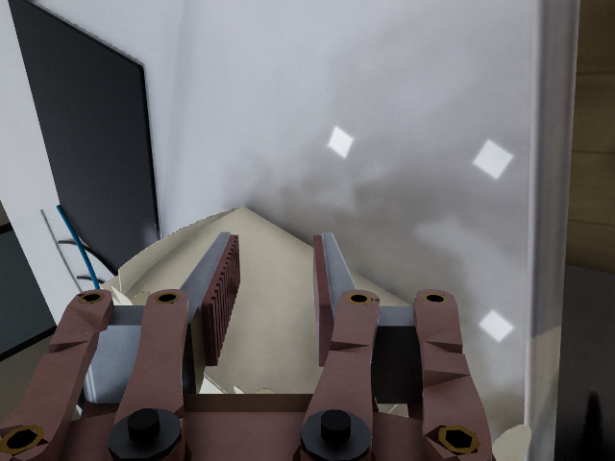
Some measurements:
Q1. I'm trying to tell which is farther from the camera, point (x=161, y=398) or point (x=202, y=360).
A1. point (x=202, y=360)

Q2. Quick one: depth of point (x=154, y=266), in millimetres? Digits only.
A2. 210

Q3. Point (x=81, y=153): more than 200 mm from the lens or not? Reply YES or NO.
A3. YES.

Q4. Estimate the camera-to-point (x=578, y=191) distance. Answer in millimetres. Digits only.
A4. 963

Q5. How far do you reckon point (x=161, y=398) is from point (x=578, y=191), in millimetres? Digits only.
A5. 1057

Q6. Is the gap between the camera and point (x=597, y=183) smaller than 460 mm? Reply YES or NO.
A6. NO.

